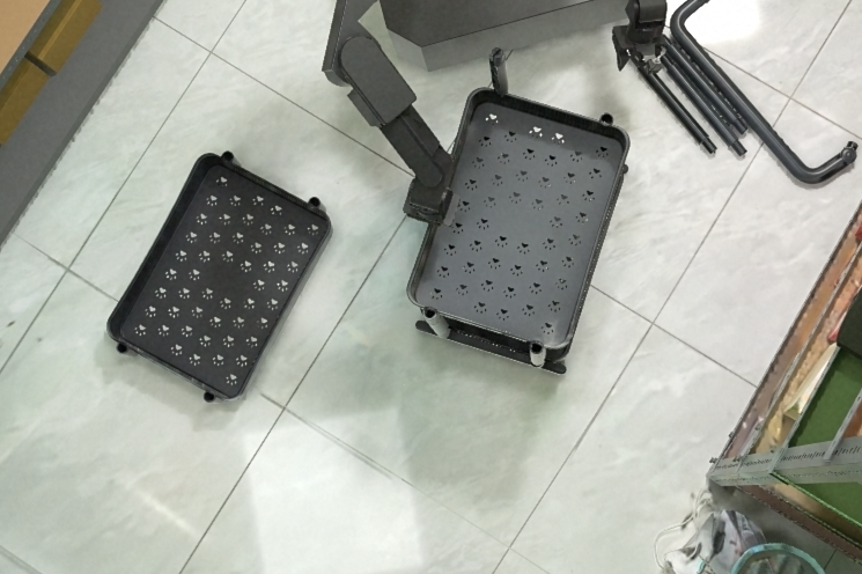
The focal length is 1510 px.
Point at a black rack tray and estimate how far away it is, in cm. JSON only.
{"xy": [150, 271], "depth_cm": 348.5}
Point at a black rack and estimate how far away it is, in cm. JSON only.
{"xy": [510, 108], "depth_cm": 313.6}
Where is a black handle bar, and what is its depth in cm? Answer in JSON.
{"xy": [744, 103], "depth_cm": 342.1}
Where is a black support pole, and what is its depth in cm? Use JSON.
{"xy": [670, 96], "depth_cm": 344.1}
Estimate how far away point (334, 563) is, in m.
3.377
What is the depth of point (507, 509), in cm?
336.8
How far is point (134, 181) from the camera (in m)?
3.522
